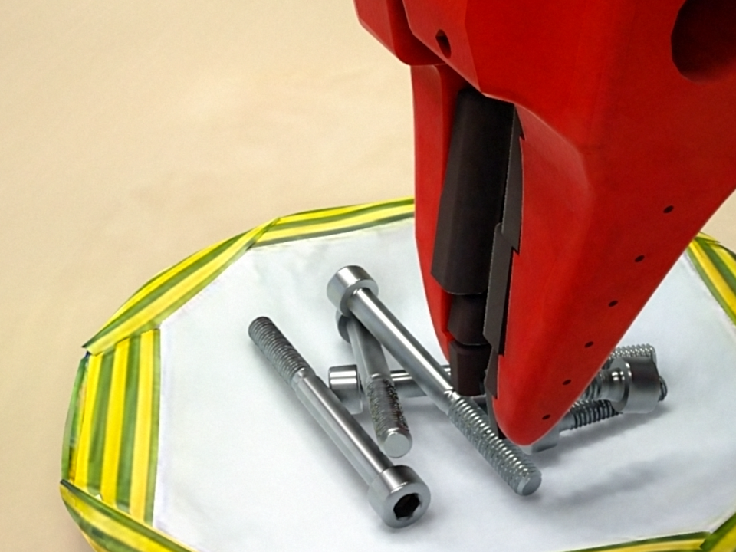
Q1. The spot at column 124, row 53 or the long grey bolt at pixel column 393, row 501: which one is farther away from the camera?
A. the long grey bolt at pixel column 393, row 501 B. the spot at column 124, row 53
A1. B

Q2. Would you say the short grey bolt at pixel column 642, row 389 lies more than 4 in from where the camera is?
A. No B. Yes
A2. B

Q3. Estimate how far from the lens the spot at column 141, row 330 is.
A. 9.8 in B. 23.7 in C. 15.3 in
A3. A

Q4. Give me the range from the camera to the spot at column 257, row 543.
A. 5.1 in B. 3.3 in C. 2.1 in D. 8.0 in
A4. D

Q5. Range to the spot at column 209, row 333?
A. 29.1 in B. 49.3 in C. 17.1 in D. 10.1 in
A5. D

